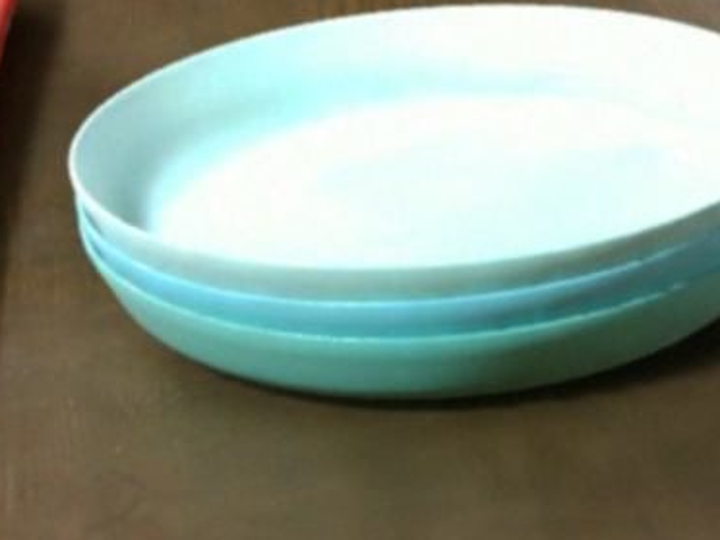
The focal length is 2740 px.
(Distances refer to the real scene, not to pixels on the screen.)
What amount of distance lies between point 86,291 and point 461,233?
102 millimetres

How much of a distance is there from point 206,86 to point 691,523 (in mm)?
229

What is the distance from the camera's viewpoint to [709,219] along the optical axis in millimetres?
621

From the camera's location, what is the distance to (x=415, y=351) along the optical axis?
611 mm

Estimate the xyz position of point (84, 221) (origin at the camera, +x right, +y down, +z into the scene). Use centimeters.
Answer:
(-6.7, -1.2, 66.6)

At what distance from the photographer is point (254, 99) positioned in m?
0.75

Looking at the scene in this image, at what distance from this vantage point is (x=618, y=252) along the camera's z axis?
609mm

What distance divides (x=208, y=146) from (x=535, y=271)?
15.9cm

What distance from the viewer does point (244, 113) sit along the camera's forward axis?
751 mm

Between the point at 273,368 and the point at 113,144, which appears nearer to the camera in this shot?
the point at 273,368

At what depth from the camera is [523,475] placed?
1.966 feet

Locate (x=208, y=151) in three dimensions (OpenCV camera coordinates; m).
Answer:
(-0.041, -0.032, 0.734)

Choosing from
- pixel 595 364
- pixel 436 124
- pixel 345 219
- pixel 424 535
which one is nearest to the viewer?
pixel 424 535

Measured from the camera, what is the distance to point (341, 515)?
1.937 ft

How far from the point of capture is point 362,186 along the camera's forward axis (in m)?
0.70

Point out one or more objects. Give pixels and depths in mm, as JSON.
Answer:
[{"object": "plate", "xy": [508, 306], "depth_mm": 606}]

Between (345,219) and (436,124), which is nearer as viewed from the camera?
(345,219)
